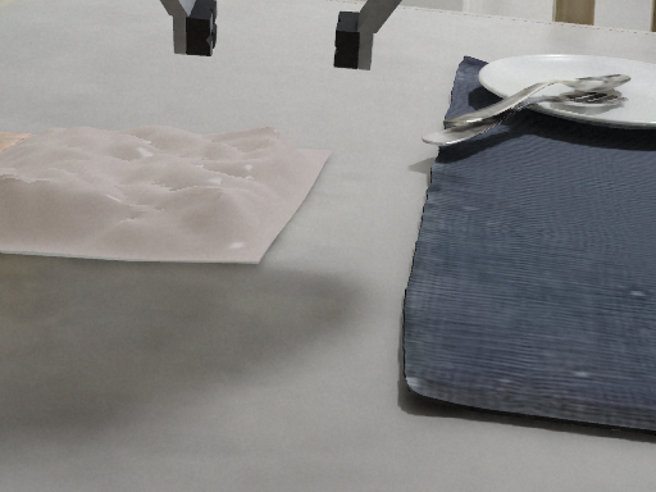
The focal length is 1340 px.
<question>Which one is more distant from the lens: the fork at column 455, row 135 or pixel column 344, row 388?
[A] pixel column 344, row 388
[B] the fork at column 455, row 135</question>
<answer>B</answer>
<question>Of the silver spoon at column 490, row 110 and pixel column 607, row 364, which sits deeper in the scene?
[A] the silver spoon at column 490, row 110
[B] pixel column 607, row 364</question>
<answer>A</answer>
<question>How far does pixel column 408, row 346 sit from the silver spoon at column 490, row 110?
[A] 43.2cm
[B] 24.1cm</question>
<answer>B</answer>
